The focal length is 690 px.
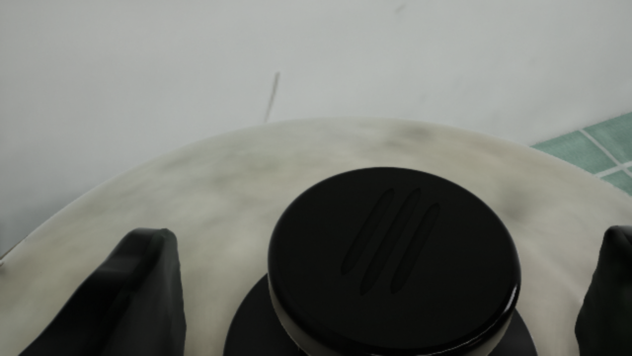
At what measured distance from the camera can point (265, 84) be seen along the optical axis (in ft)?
1.005

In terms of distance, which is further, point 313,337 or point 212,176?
point 212,176

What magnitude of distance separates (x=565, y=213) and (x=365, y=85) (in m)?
0.191

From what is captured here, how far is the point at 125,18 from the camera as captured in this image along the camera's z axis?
25.8 cm

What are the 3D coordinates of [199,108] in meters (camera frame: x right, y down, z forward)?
(-0.051, -0.030, 0.299)

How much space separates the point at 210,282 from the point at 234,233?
13mm

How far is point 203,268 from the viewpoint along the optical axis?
0.439 feet

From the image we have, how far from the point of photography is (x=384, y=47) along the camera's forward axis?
0.323 m

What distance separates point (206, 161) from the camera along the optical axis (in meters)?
0.170

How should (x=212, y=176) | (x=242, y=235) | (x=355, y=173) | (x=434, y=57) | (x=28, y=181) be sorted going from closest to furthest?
(x=355, y=173) → (x=242, y=235) → (x=212, y=176) → (x=28, y=181) → (x=434, y=57)

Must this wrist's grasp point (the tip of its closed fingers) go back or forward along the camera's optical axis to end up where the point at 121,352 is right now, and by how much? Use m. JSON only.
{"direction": "back", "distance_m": 0.026}

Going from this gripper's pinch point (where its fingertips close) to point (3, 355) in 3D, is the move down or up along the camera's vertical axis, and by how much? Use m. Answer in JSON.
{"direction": "down", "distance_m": 0.019}

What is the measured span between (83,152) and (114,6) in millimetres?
67

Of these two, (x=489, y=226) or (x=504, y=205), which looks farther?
(x=504, y=205)

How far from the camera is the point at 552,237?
0.144 meters

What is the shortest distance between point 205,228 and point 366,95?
20.6 cm

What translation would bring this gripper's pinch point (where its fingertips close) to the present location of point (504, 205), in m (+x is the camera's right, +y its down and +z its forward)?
(0.032, -0.009, 0.047)

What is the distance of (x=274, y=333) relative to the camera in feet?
0.381

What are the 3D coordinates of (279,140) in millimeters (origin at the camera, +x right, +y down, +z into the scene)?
(-9, -10, 176)

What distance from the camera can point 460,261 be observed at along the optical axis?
0.095 m

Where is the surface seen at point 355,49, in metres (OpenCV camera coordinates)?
(0.018, -0.059, 0.316)

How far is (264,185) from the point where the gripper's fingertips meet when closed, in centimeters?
5.7

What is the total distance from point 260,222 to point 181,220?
19 mm

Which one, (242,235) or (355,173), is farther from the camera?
(242,235)

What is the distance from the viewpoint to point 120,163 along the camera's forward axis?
0.300 meters

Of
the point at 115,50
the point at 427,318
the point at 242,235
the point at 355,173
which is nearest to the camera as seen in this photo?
the point at 427,318
